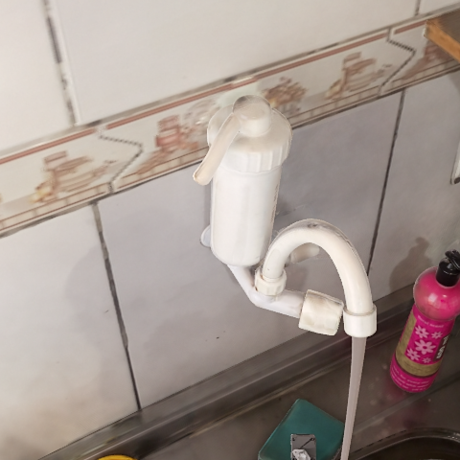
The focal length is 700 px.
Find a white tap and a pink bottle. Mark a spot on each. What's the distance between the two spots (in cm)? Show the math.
White tap: at (247, 183), depth ≈ 60.7 cm
Pink bottle: at (420, 375), depth ≈ 95.8 cm
Offset across the image ≈ 34.0 cm
Depth offset = 95.8 - 60.7 = 35.1 cm
Distance = sqrt(offset across the image^2 + depth offset^2) = sqrt(34.0^2 + 35.1^2) = 48.9 cm
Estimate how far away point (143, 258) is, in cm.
72.7
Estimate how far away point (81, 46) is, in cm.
53.4
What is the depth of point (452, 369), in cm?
102.4
